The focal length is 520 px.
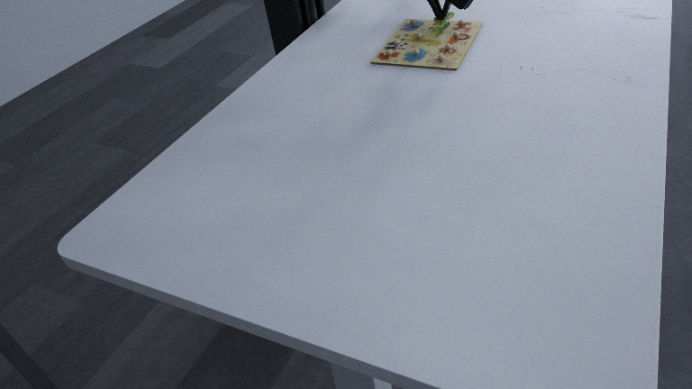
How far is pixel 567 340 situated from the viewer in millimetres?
529

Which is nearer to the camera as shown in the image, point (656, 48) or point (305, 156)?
point (305, 156)

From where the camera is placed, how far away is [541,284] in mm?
587

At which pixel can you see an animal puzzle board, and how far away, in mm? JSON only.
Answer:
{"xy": [427, 30], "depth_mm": 1147}

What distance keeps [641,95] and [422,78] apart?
37.1cm

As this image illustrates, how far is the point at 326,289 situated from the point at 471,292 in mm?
168

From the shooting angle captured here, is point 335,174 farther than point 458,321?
Yes

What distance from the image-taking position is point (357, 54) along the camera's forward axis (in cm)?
110.9

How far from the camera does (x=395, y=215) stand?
705 millimetres

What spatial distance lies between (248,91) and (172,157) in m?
0.231

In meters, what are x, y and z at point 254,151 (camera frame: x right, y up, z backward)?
(-0.152, 0.071, -0.869)

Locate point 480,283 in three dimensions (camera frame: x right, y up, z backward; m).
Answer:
(0.155, -0.102, -0.599)

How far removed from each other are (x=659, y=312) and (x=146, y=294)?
0.600 m

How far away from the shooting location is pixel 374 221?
0.702 metres

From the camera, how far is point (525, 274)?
60.1cm

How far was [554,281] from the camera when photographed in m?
0.588

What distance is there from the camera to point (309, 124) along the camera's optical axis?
2.996 feet

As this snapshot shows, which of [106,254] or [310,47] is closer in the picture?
[106,254]
